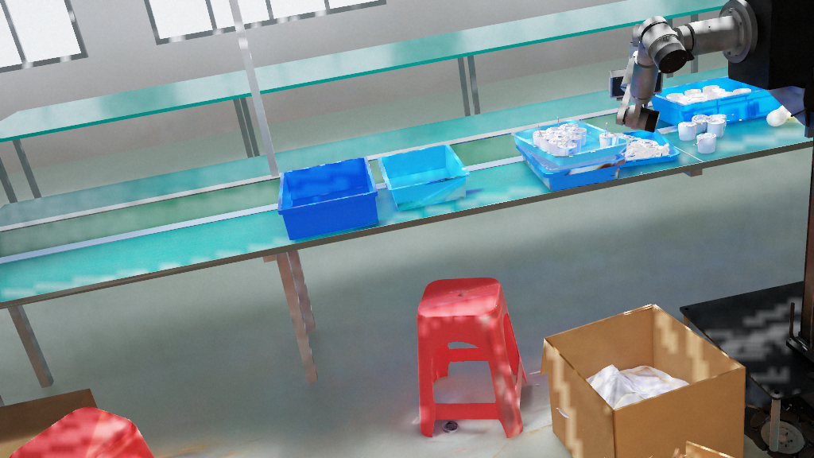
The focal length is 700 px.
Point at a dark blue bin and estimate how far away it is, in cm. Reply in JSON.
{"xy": [344, 189], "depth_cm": 255.3}
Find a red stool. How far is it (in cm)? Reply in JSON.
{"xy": [484, 308], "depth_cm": 221.7}
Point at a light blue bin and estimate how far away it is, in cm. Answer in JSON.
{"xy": [447, 181], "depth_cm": 226.6}
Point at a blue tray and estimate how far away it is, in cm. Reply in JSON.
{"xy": [560, 181], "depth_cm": 222.6}
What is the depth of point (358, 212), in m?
2.196
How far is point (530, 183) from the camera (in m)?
2.340
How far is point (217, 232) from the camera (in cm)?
237.9
